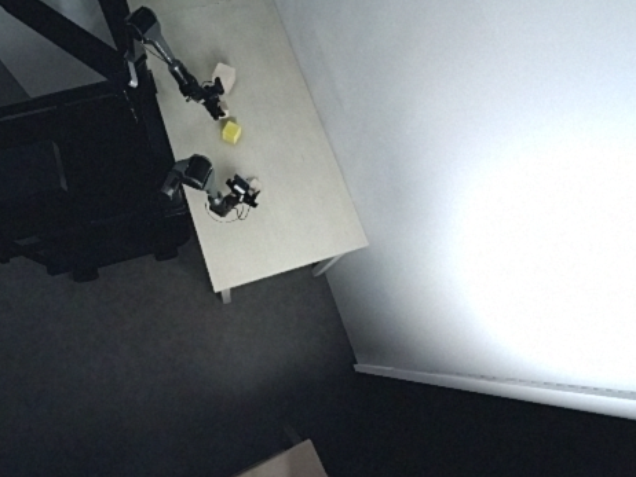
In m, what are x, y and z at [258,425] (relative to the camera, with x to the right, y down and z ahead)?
(-0.370, 1.084, 1.995)

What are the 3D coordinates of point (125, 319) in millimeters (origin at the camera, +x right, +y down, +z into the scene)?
(-1175, 490, 1981)

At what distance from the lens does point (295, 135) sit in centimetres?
174.4

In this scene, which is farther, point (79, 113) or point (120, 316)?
point (120, 316)

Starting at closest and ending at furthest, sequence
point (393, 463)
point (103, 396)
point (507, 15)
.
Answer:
point (507, 15)
point (103, 396)
point (393, 463)

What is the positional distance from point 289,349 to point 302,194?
1008 mm

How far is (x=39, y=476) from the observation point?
5.342 ft

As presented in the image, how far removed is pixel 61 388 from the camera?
178.2 cm

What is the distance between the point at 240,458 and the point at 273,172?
157.3 centimetres

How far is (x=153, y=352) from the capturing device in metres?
1.966

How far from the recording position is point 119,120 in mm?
1577

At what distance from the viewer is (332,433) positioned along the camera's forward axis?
6.840ft

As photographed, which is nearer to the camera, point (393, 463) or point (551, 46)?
point (551, 46)

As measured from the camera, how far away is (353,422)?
2.132 m

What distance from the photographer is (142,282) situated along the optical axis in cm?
206.9

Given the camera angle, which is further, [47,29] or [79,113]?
[47,29]

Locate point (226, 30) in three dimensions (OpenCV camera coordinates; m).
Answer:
(-0.484, -1.008, 1.832)

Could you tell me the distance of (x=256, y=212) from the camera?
1.589 metres

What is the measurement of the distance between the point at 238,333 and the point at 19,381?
1.292 metres

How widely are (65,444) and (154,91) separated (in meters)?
1.933

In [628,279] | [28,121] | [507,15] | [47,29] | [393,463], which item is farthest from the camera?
[393,463]

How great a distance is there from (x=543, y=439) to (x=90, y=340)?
99.08 inches

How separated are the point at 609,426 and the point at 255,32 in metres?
2.345
